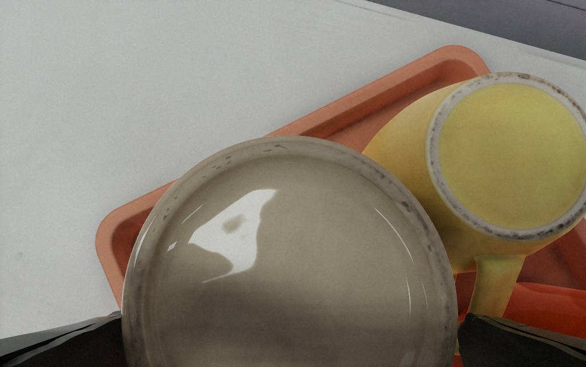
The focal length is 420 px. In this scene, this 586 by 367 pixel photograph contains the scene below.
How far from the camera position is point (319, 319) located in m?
0.093

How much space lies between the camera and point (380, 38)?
274 millimetres

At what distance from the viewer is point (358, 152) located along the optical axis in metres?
0.098

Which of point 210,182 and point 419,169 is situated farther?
point 419,169

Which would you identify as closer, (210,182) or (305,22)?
(210,182)

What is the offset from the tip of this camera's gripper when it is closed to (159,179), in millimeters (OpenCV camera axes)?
(-85, -40, 136)

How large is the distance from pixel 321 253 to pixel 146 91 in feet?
0.692

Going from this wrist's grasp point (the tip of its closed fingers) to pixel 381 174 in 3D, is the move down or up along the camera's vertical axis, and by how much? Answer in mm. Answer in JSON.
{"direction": "up", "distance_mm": 40}

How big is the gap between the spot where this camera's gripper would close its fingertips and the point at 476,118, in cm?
8.5

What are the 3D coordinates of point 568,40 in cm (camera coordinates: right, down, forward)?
(20.8, -10.8, 31.6)

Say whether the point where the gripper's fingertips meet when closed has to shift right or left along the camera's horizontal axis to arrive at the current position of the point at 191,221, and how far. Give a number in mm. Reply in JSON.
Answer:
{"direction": "left", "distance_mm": 26}

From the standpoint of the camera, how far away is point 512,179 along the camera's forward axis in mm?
135

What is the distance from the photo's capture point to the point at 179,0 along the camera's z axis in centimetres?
27.8

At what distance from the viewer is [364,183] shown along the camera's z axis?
0.319ft

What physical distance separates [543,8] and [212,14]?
230 millimetres

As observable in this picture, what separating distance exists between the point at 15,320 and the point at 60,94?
0.452 feet

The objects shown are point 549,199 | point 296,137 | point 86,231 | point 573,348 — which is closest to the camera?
point 573,348

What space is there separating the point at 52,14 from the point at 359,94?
0.691 feet

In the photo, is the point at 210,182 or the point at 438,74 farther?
the point at 438,74

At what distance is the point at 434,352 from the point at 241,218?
51 mm

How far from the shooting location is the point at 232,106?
26.5cm

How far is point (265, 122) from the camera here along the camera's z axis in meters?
0.263

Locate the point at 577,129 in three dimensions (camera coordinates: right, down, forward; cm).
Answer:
(9.3, -1.7, 13.7)

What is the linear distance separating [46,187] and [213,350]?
0.213 meters

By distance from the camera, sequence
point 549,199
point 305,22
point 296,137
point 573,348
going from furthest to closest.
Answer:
point 305,22
point 549,199
point 296,137
point 573,348

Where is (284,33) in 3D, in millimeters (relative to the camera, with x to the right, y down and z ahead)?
(-5, -98, 274)

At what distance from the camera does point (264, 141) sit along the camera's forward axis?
0.321 feet
